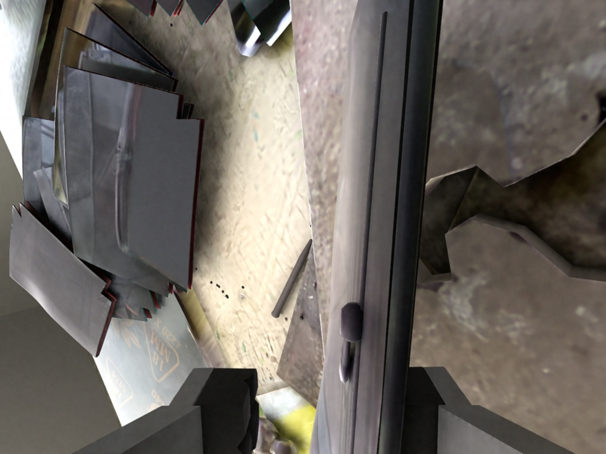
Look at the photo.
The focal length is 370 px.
[request] Based on this photo, what's the distance between the spot at pixel x=271, y=11 and the spot at pixel x=7, y=5?
A) 80.8cm
B) 171.3cm
C) 38.1cm
[reply] C
[request] Based on this photo, what's the distance between the spot at pixel x=488, y=208 and the spot at pixel x=395, y=328?
A) 8.9cm
B) 17.0cm
[reply] B
[request] Based on this photo, what's the distance between the spot at pixel x=499, y=401 and the spot at pixel x=369, y=59?
A) 33.0cm
B) 19.4cm
C) 56.0cm
D) 95.3cm
[reply] B
[request] distance camera the spot at pixel x=488, y=208
A) 11.2cm
B) 20.4cm
[reply] B
[request] How far is the spot at pixel x=395, y=328 from where the picture was taken?
A) 6.1cm
B) 4.2cm
C) 1.9cm
D) 2.8cm
[reply] A
[request] Are the camera and the spot at pixel x=7, y=5 separated by more than 100cm?
A) Yes
B) No
[reply] B
[request] The spot at pixel x=463, y=134 vs the spot at pixel x=369, y=59: how much deeper into the scene is the first?
A) 9.7cm
B) 43.6cm
C) 26.5cm
D) 16.0cm
[reply] A
